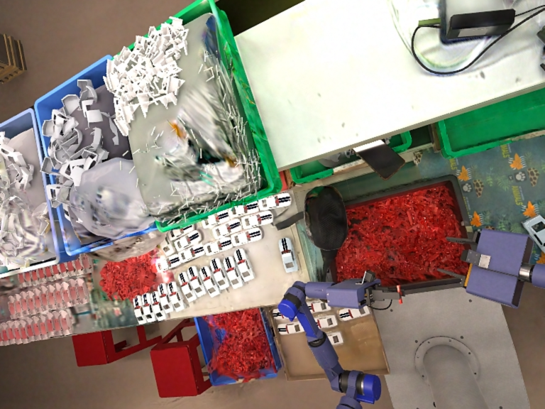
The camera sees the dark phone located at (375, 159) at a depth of 34.6 inches.
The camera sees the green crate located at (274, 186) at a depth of 30.3 inches.
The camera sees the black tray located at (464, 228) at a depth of 35.0 inches.
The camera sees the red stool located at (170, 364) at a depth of 67.1 inches.
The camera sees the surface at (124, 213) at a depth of 31.6 inches.
